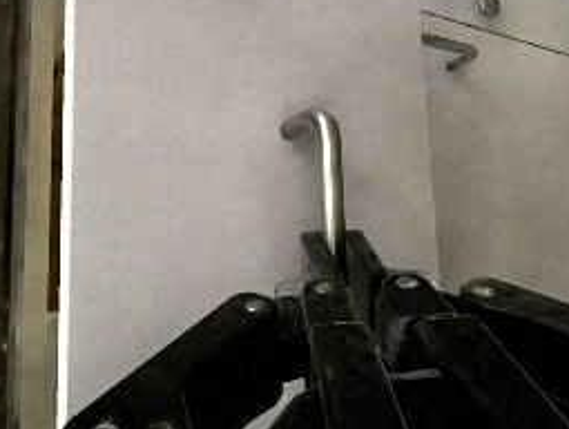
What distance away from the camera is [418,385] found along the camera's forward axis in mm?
98

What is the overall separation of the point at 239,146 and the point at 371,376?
11.3cm

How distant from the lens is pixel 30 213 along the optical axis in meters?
0.26

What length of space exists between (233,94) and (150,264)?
6.9cm

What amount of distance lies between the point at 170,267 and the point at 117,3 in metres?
0.09

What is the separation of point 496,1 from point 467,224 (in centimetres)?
19.6

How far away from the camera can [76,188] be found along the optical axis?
0.15m

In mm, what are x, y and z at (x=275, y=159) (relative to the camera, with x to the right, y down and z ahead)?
(-4, -20, 192)

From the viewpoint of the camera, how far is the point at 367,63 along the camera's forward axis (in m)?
0.22

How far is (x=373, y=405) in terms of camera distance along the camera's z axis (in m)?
0.08

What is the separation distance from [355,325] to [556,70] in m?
0.48

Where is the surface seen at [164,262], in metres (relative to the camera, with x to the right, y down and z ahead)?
(-0.040, 0.016, 0.164)

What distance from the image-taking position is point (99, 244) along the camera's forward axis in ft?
0.50

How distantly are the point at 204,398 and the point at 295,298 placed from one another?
0.130ft

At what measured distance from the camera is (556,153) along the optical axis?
0.48 m

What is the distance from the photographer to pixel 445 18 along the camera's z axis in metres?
0.43

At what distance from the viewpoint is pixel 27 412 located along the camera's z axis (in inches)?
9.74

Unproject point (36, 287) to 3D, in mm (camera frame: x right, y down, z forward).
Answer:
(-132, 39, 257)
